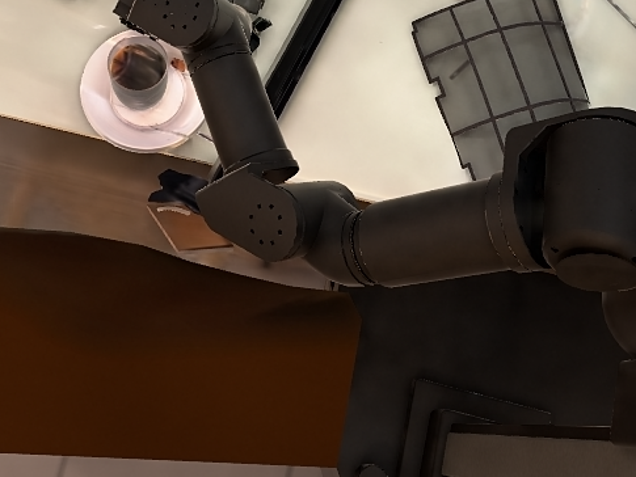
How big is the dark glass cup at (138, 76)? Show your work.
True span ≈ 10.6 cm
Edges: (138, 35), (138, 109)
Span in the image = 109 − 35 = 74 px
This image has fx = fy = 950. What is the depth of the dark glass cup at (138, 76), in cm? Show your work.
Distance from the camera = focal length × true span ÷ span in the image = 950 × 10.6 ÷ 74 = 136.1 cm
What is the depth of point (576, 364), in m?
1.755
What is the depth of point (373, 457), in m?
1.689
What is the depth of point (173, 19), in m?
1.036
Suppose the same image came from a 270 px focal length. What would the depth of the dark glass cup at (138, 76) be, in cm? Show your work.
Distance from the camera = focal length × true span ÷ span in the image = 270 × 10.6 ÷ 74 = 38.7 cm
